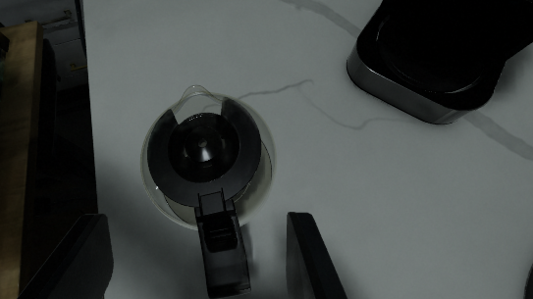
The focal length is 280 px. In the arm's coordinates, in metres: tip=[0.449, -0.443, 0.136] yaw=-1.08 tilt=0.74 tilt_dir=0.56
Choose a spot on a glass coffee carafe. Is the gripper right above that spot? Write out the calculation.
Glass coffee carafe: pixel (201, 137)
Going straight down, the gripper lands at: (230, 236)
Gap right in the picture: about -0.022 m
Gap up in the picture: about 0.072 m
Picture right, in the arm's axes = (cos(yaw), sin(yaw)) = (cos(-1.08), sin(-1.08)) = (0.471, -0.882)
Picture up, in the arm's axes = (-sin(yaw), cos(yaw)) = (0.882, 0.471)
Move = gap right * picture right + gap up * picture up = -0.022 * (0.471, -0.882) + 0.072 * (0.882, 0.471) = (0.053, 0.053) m
New position = tip + move = (0.449, -0.443) + (0.053, 0.053) = (0.502, -0.390) m
Length of the move = sqrt(0.053^2 + 0.053^2) = 0.075 m
Lined up (within 0.02 m)? 0.075 >= 0.02, so no
